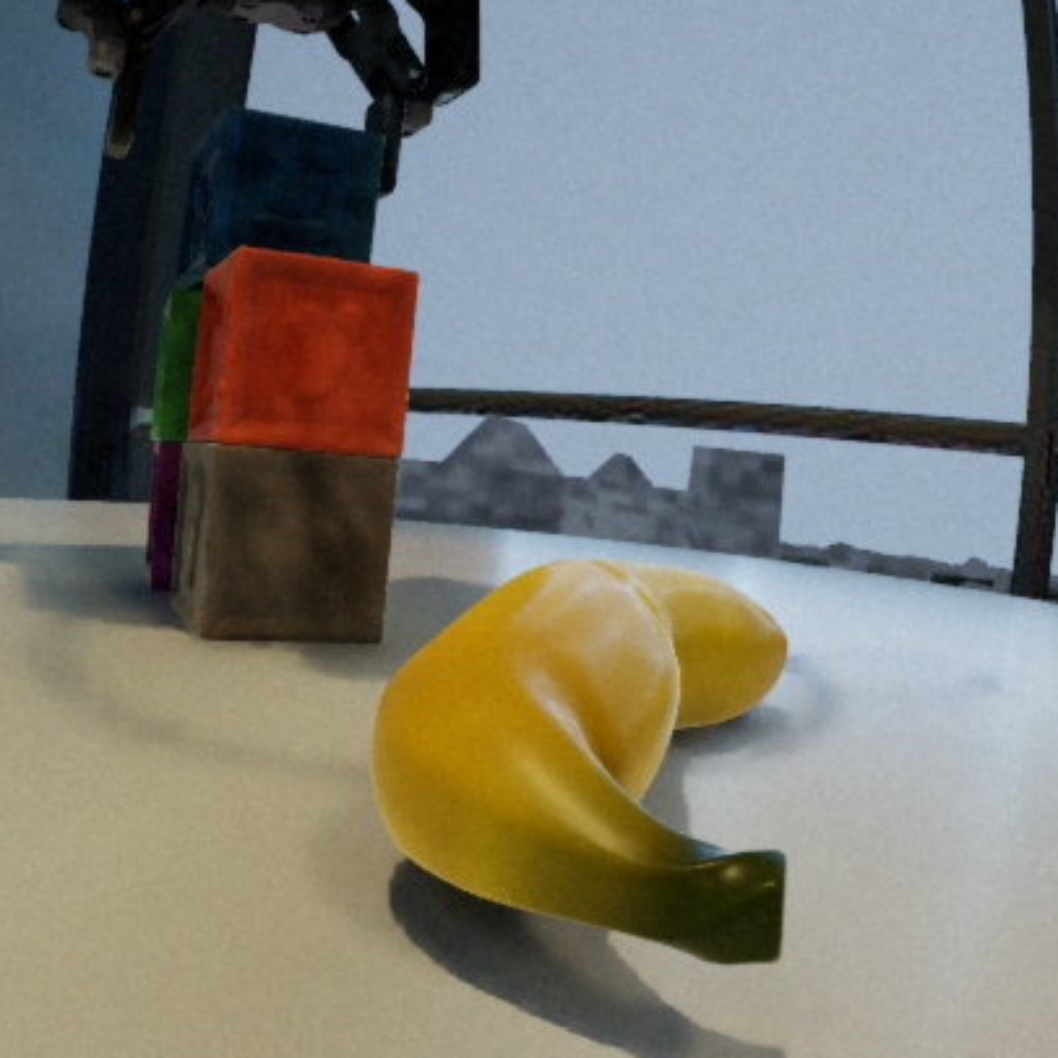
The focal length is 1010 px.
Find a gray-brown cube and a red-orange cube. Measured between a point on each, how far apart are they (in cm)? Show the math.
Gray-brown cube: pixel (256, 525), depth ≈ 27.2 cm
Red-orange cube: pixel (350, 327), depth ≈ 27.7 cm
Offset in the image plane ≈ 6.1 cm
Depth offset = 27.7 - 27.2 = 0.5 cm
Straight-line distance = √(offset in the image plane² + depth offset²) = √(6.1² + 0.5²) = 6.1 cm
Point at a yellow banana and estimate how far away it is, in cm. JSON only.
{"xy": [491, 785], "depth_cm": 9.5}
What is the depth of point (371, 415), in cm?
28.4
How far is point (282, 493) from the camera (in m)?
0.28
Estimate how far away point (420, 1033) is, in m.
0.09
